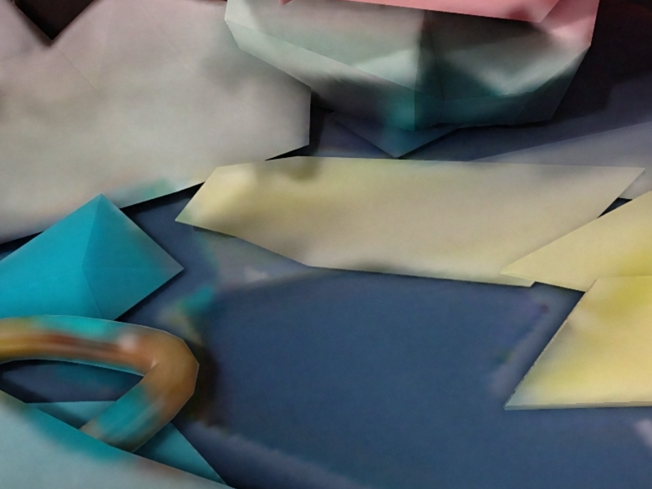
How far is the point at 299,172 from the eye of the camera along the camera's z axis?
137 millimetres

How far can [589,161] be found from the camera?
0.13 m

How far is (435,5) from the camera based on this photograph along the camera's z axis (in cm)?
11.3

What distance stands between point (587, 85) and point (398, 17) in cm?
5.5

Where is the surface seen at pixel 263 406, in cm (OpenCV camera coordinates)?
(-1.2, 3.0, 10.2)

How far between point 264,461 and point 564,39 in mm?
103

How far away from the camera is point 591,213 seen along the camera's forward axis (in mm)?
117

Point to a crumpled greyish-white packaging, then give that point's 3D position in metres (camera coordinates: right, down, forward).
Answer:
(180, 94), at (-0.038, -0.039, 0.143)

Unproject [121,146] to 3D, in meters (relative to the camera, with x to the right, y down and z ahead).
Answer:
(-0.053, -0.025, 0.140)

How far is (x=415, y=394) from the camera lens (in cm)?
10.0

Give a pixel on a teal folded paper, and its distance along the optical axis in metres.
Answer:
(100,278), 0.121 metres

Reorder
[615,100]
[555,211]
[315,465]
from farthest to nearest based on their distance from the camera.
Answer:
1. [615,100]
2. [555,211]
3. [315,465]

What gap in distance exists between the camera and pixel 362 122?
14.6 cm

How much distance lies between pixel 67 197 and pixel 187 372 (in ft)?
0.21

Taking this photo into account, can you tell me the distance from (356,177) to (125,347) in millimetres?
64

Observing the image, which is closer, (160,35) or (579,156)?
(579,156)

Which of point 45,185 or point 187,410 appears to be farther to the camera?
point 45,185

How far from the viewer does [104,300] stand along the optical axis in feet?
0.39

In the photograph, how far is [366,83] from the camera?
134mm

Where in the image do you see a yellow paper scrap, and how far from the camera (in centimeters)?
[454,201], 12.4 centimeters
